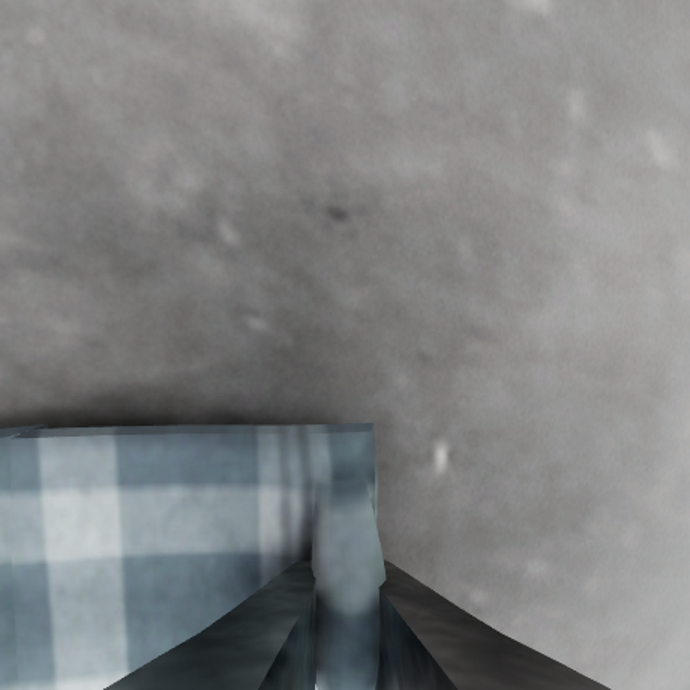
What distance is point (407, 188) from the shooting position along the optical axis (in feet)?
0.41

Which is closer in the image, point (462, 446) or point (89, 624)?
point (89, 624)

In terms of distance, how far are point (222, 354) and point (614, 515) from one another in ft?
0.53

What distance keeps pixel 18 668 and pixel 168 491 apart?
0.05m

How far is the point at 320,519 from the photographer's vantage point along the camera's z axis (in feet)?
0.28

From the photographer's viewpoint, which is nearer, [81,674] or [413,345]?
[81,674]

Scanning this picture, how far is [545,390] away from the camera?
0.16 metres

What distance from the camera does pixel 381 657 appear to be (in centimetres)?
7.6

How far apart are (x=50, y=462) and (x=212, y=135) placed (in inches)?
2.91

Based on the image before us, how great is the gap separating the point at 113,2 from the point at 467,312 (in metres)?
0.11

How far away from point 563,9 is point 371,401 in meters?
0.13

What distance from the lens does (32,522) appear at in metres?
0.09

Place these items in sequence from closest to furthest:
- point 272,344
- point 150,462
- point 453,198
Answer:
point 150,462 → point 272,344 → point 453,198

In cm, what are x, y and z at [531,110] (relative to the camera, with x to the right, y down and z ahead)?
(5.4, -6.8, 14.1)

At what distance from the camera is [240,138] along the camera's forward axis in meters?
0.10

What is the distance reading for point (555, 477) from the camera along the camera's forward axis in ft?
0.53

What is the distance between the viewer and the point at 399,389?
129 mm

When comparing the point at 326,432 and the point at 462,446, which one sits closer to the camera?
the point at 326,432

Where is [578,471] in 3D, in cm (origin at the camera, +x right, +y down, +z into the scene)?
(8.3, 4.5, 16.8)

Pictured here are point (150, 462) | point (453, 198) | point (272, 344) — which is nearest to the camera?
point (150, 462)

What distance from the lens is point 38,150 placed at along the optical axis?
87mm

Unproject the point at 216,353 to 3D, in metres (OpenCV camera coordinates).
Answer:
(-0.029, 0.002, 0.105)

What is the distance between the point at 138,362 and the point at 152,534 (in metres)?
0.04
